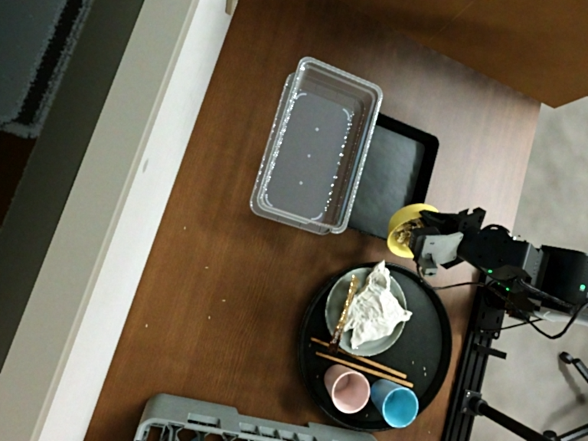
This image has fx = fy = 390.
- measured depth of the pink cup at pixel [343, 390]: 81.3 cm
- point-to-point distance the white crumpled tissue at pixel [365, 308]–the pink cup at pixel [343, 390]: 17.7 cm
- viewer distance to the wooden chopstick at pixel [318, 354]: 81.1 cm
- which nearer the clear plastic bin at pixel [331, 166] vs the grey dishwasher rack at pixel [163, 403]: the grey dishwasher rack
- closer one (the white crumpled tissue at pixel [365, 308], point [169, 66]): point [169, 66]
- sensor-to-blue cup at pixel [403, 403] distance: 80.9 cm
